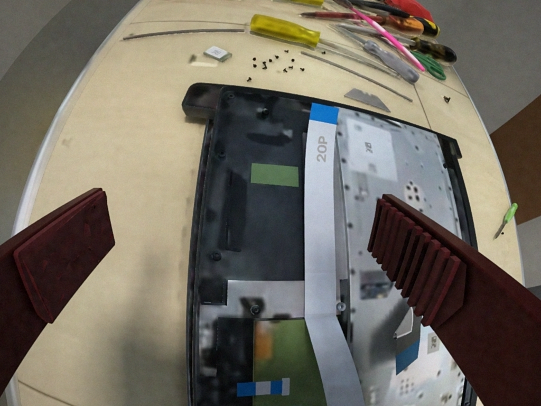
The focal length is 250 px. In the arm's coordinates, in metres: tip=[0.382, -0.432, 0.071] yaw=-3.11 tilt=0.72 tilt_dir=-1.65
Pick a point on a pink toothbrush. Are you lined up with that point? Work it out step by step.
Pink toothbrush: at (399, 46)
Where the gripper would land if lowered vertically: (232, 252)
Gap right in the picture ≈ 0.221 m
Gap up in the picture ≈ 0.295 m
Picture right, in the arm's axes = (cos(yaw), sin(yaw)) = (cos(-3.11), sin(-3.11)) = (-1.000, -0.032)
Picture up, in the arm's axes = (-sin(yaw), cos(yaw)) = (0.032, -1.000)
Move = gap right · picture right + gap up · picture up = 0.221 · (-1.000, -0.032) + 0.295 · (0.032, -1.000) = (-0.212, -0.302) m
New position = tip + move = (0.382, -0.432) + (-0.212, -0.302) = (0.170, -0.734) m
Distance to move = √((-0.212)² + (-0.302)²) = 0.369 m
Lined up (within 0.02 m)? 0.369 ≥ 0.02, so no
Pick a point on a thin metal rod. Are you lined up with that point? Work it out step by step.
Thin metal rod: at (380, 84)
Where the gripper would land if lowered vertically: (232, 252)
Gap right in the picture ≈ 0.157 m
Gap up in the picture ≈ 0.194 m
Picture right, in the arm's axes = (cos(yaw), sin(yaw)) = (cos(-3.11), sin(-3.11)) = (-1.000, -0.032)
Picture up, in the arm's axes = (-sin(yaw), cos(yaw)) = (0.032, -1.000)
Move = gap right · picture right + gap up · picture up = 0.157 · (-1.000, -0.032) + 0.194 · (0.032, -1.000) = (-0.151, -0.199) m
New position = tip + move = (0.382, -0.432) + (-0.151, -0.199) = (0.231, -0.631) m
Distance to move = √((-0.151)² + (-0.199)²) = 0.250 m
Lined up (within 0.02 m)? 0.250 ≥ 0.02, so no
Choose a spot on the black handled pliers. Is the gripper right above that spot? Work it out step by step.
Black handled pliers: at (380, 11)
Where the gripper would land if lowered vertically: (232, 252)
Gap right in the picture ≈ 0.206 m
Gap up in the picture ≈ 0.376 m
Picture right, in the arm's axes = (cos(yaw), sin(yaw)) = (cos(-3.11), sin(-3.11)) = (-1.000, -0.032)
Picture up, in the arm's axes = (-sin(yaw), cos(yaw)) = (0.032, -1.000)
Move = gap right · picture right + gap up · picture up = 0.206 · (-1.000, -0.032) + 0.376 · (0.032, -1.000) = (-0.194, -0.383) m
New position = tip + move = (0.382, -0.432) + (-0.194, -0.383) = (0.188, -0.815) m
Distance to move = √((-0.194)² + (-0.383)²) = 0.429 m
Lined up (within 0.02 m)? 0.429 ≥ 0.02, so no
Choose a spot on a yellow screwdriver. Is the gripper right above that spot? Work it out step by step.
Yellow screwdriver: at (281, 26)
Where the gripper would land if lowered vertically: (232, 252)
Gap right in the picture ≈ 0.037 m
Gap up in the picture ≈ 0.243 m
Picture right, in the arm's axes = (cos(yaw), sin(yaw)) = (cos(-3.11), sin(-3.11)) = (-1.000, -0.032)
Picture up, in the arm's axes = (-sin(yaw), cos(yaw)) = (0.032, -1.000)
Move = gap right · picture right + gap up · picture up = 0.037 · (-1.000, -0.032) + 0.243 · (0.032, -1.000) = (-0.029, -0.244) m
New position = tip + move = (0.382, -0.432) + (-0.029, -0.244) = (0.353, -0.676) m
Distance to move = √((-0.029)² + (-0.244)²) = 0.246 m
Lined up (within 0.02 m)? 0.246 ≥ 0.02, so no
